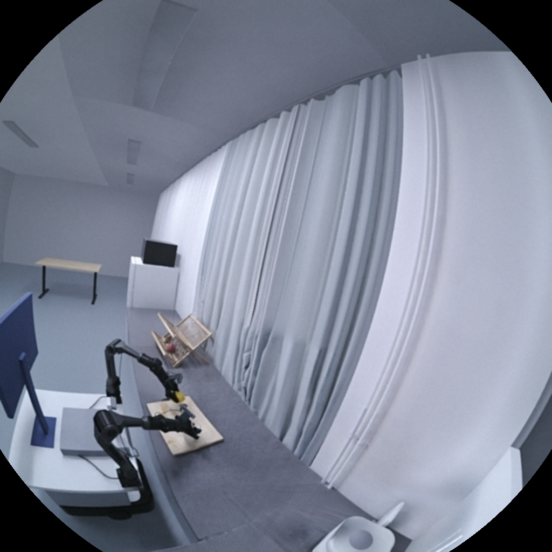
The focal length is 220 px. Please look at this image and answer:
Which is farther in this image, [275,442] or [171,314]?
[171,314]

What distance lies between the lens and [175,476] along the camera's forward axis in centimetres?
59.2

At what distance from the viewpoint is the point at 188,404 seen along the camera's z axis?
42.39 inches

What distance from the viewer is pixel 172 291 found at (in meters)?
2.541

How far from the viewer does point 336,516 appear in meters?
0.511

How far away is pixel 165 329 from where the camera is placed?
199.8 cm

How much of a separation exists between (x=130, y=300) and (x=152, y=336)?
2.556ft

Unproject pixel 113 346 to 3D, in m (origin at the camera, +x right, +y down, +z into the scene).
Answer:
(-0.829, 0.359, 0.898)

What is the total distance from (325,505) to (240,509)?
359 millimetres

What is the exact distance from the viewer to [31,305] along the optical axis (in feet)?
1.943

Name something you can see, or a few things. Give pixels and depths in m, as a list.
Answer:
- dish rack (176, 361): 1.435 m

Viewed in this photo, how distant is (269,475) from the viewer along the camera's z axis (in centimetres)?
72.6

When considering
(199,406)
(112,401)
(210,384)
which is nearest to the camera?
(112,401)

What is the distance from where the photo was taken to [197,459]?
0.727m

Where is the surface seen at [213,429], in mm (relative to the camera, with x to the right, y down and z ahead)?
(-320, 788, 937)

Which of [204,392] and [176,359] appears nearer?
[204,392]

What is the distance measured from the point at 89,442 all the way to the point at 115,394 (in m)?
0.397

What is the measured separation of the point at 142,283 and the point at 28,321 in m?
1.785
